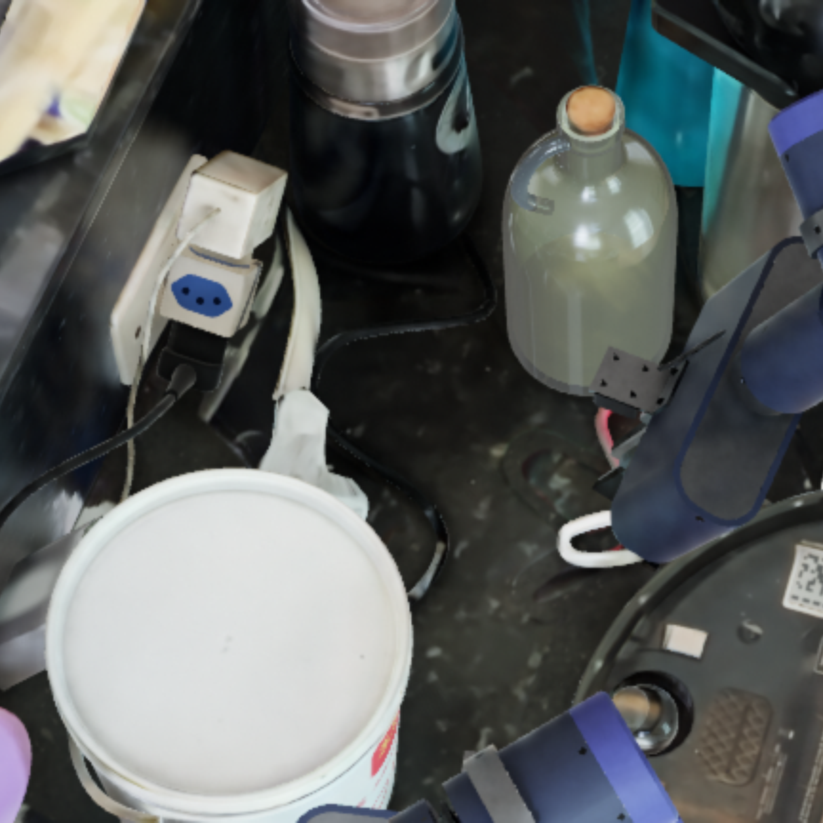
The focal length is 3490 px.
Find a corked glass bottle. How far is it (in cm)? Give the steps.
Pixel: (593, 242)
Edges: (502, 241), (676, 241)
Apparent size = 676 - 502 = 174 px
Physical size ≈ 9.5 cm
Depth = focal length × physical size / apparent size = 3490 × 9.5 / 174 = 190.5 cm
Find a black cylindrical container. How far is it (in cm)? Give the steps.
Pixel: (372, 101)
Edges: (289, 133), (476, 127)
Apparent size = √((476 - 289)² + (133 - 127)²) = 187 px
Physical size ≈ 10.7 cm
Depth = focal length × physical size / apparent size = 3490 × 10.7 / 187 = 199.7 cm
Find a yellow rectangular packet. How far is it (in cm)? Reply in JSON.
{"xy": [50, 71], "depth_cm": 185.1}
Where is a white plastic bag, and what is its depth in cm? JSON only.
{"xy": [290, 414], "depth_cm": 189.7}
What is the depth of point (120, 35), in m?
1.860
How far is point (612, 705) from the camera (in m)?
1.379
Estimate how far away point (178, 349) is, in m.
2.001
